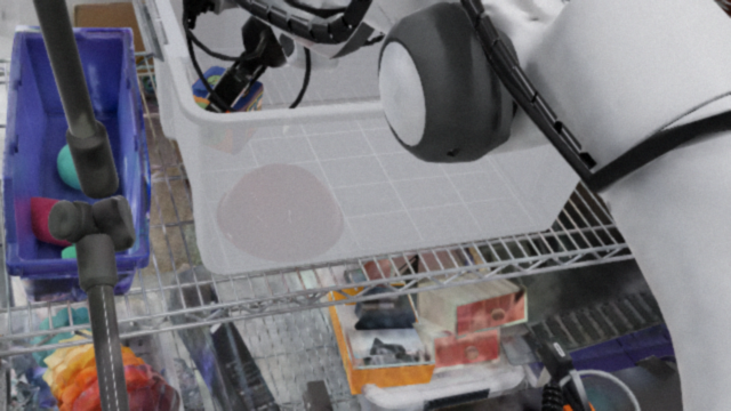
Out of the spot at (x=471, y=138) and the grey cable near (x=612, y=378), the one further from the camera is the grey cable near (x=612, y=378).
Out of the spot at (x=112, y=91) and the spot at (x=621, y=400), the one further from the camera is the spot at (x=112, y=91).
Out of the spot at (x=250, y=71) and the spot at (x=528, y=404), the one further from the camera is the spot at (x=250, y=71).
